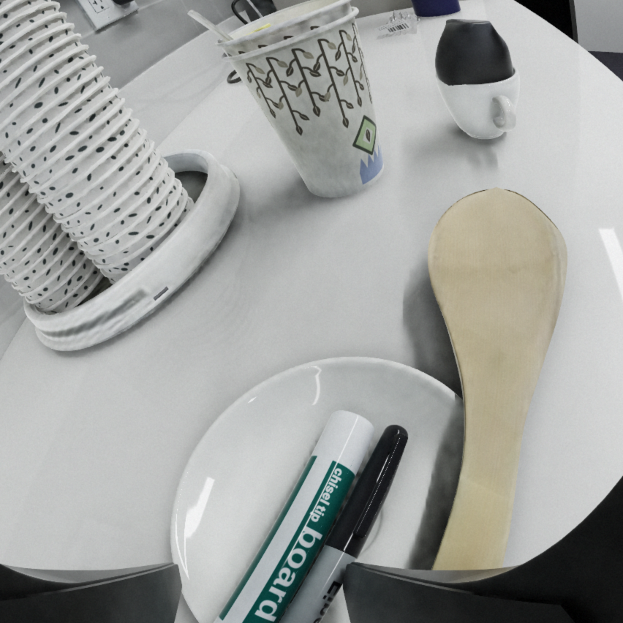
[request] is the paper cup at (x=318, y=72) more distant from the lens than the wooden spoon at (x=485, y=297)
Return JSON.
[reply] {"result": true}
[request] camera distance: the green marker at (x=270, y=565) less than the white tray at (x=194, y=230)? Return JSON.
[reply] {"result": true}
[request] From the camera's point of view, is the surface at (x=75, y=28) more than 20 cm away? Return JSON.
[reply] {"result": true}
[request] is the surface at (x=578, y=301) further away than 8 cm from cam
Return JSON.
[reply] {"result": true}
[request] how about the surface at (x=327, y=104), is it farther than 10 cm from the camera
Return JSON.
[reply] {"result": true}
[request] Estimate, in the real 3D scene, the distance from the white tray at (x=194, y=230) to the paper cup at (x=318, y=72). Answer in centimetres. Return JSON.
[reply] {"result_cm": 13.0}
